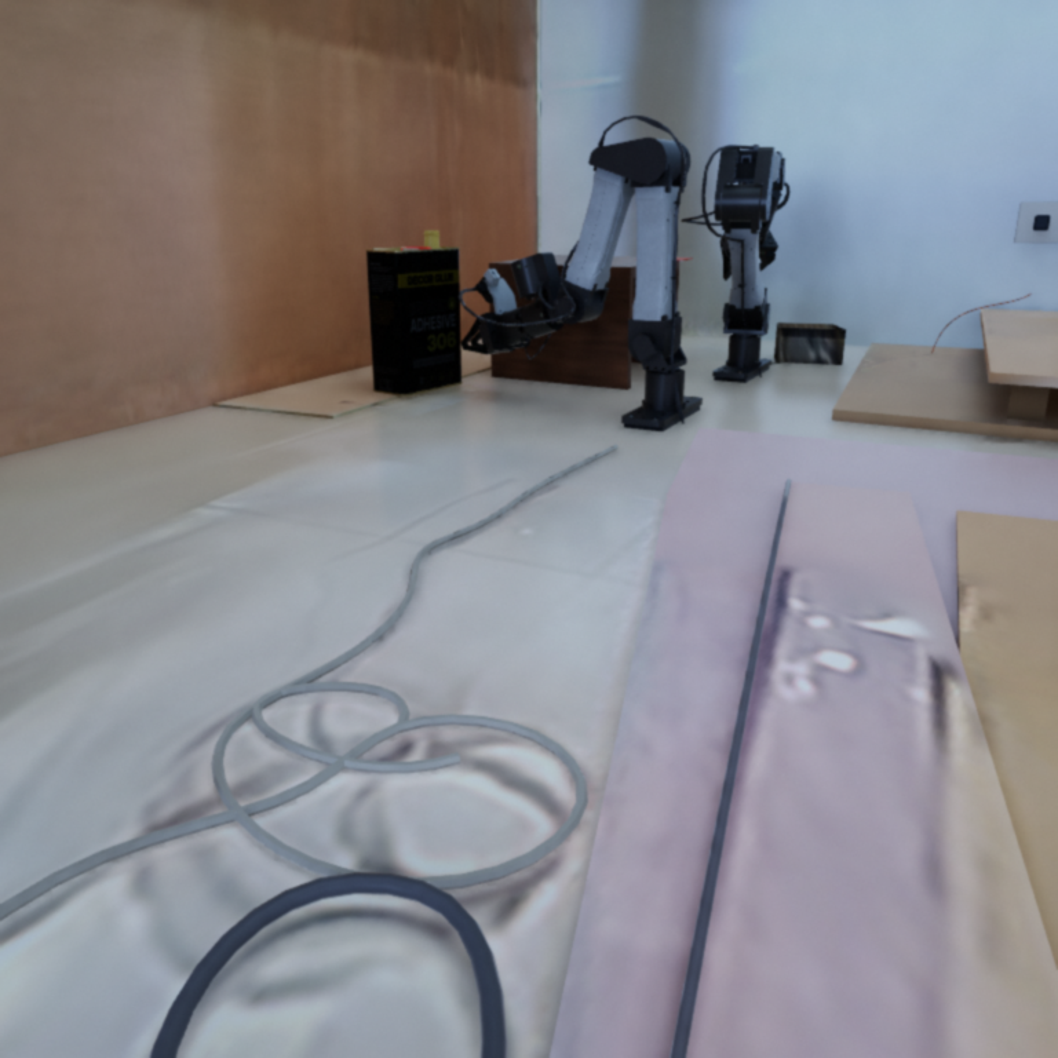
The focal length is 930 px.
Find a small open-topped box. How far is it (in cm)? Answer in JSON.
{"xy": [799, 338], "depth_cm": 200.0}
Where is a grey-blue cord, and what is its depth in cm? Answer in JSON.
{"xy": [385, 624], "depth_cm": 75.4}
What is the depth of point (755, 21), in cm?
216.7
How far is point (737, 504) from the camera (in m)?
1.064
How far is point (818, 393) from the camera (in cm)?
170.1
